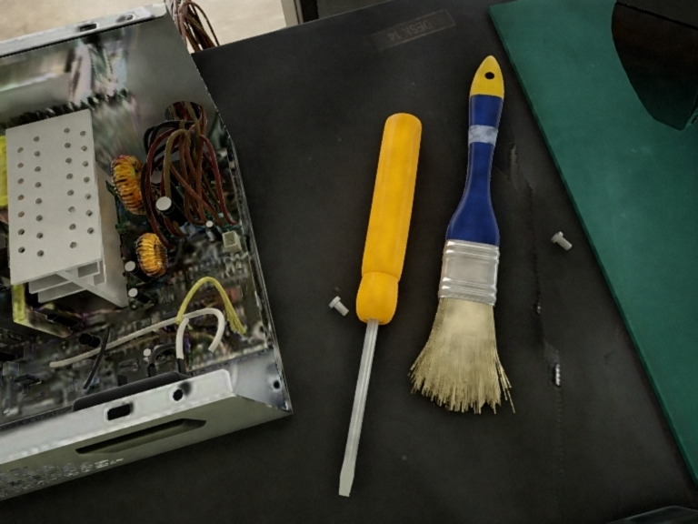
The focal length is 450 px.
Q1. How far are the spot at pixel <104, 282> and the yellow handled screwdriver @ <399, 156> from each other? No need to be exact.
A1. 0.14 m

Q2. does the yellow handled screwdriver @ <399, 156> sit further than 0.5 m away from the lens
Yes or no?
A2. No

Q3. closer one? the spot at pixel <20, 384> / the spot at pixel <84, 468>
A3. The spot at pixel <84, 468>

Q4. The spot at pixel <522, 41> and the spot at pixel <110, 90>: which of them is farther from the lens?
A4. The spot at pixel <522, 41>

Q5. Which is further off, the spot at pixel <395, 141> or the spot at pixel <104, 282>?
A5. The spot at pixel <395, 141>

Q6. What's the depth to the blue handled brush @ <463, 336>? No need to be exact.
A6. 0.18 m

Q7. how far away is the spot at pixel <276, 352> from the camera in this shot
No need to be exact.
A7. 0.19 m

